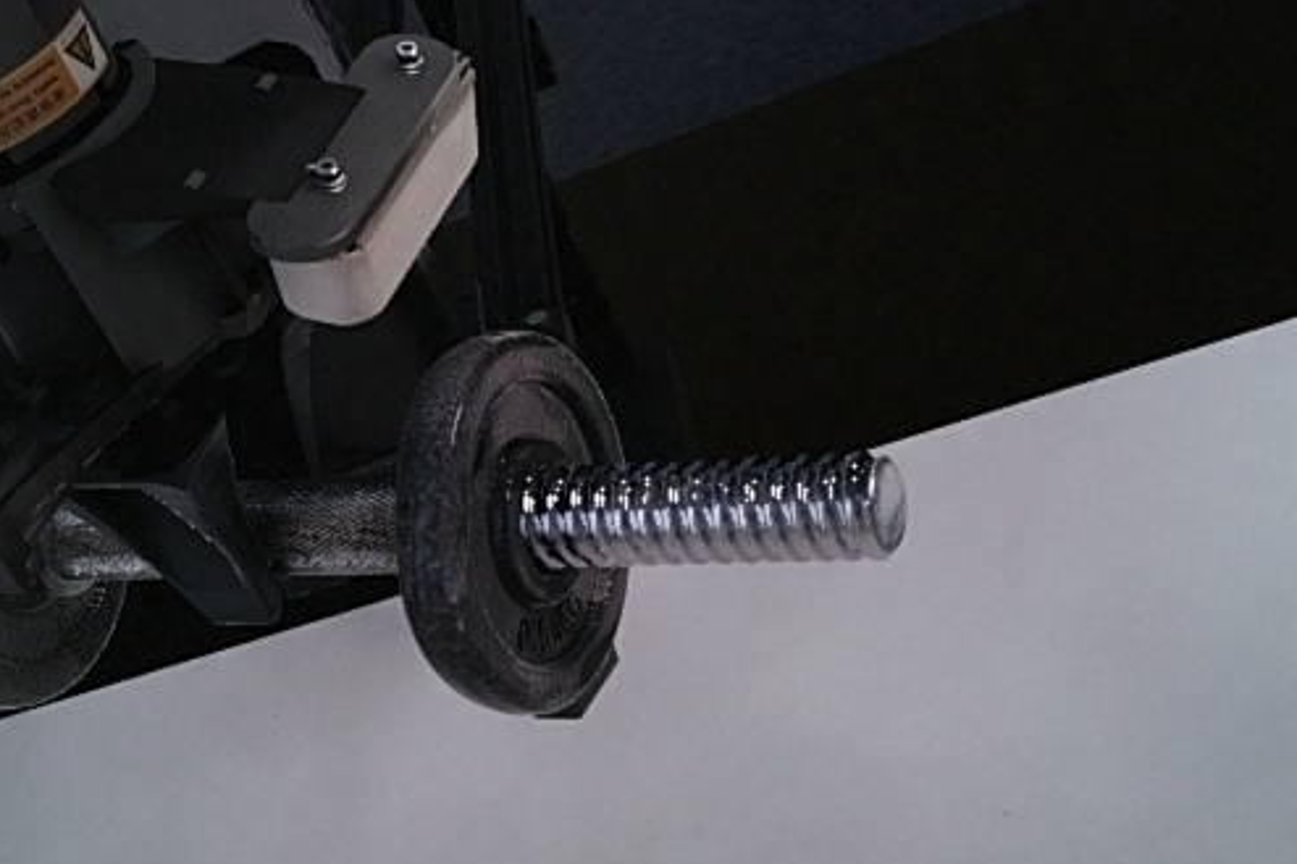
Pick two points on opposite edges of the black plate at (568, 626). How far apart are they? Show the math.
Real size ~ 9.1 cm
Opposite edges: (501, 331), (520, 716)
Apparent size = sqrt((520 - 501)**2 + (716 - 331)**2) = 385 px
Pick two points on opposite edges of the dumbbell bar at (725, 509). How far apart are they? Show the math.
Real size ~ 9.1 cm
Opposite edges: (520, 515), (905, 505)
Apparent size = sqrt((905 - 520)**2 + (515 - 505)**2) = 385 px
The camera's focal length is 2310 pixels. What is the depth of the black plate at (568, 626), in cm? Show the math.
Depth = focal length * real size / apparent size = 2310 * 9.1 / 385 = 54.6 cm
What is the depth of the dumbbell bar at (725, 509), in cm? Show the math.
Depth = focal length * real size / apparent size = 2310 * 9.1 / 385 = 54.6 cm
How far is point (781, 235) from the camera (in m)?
2.280
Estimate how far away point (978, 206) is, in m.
2.183
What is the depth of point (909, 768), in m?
0.692
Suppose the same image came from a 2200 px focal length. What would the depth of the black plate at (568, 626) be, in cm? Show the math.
Depth = focal length * real size / apparent size = 2200 * 9.1 / 385 = 52.0 cm
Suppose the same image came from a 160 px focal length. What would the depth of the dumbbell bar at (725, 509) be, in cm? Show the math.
Depth = focal length * real size / apparent size = 160 * 9.1 / 385 = 3.8 cm
